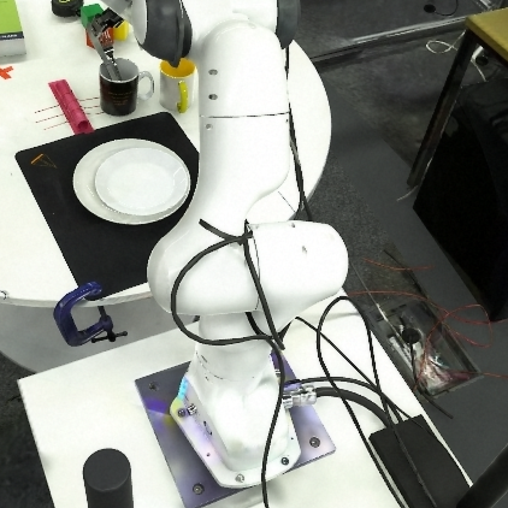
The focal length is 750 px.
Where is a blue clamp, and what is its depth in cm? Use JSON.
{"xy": [70, 338], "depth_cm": 143.1}
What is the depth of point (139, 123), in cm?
169.0
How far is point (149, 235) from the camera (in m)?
1.473
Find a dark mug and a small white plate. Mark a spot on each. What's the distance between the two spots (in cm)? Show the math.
Dark mug: pixel (127, 96), depth ≈ 166.1 cm
Small white plate: pixel (142, 169), depth ≈ 156.9 cm
Gap in the image plane ≈ 17.3 cm
Depth gap = 166.1 - 156.9 = 9.2 cm
Total distance = sqrt(gap in the image plane^2 + depth gap^2) = sqrt(17.3^2 + 9.2^2) = 19.6 cm
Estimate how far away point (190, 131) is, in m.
1.687
